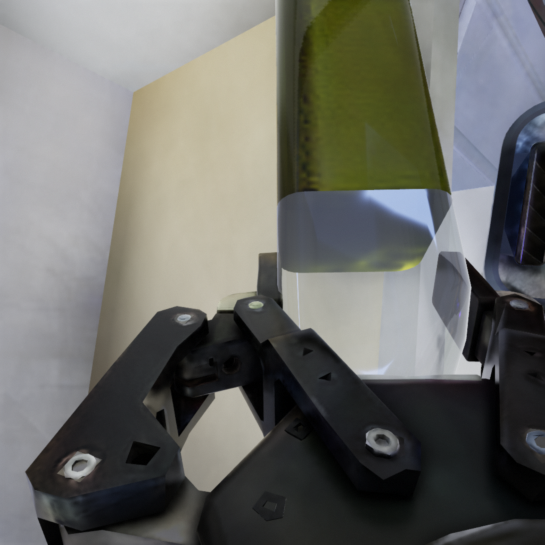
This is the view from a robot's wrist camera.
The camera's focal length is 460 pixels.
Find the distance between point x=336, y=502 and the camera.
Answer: 7.2 cm.
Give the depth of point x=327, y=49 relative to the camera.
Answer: 17.4 cm.
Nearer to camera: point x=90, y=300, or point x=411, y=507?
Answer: Point x=411, y=507.
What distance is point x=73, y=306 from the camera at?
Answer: 40.2 cm.
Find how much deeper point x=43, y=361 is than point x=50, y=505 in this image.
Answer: 31.0 cm.
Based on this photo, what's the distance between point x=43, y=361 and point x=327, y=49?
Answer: 33.5 cm.
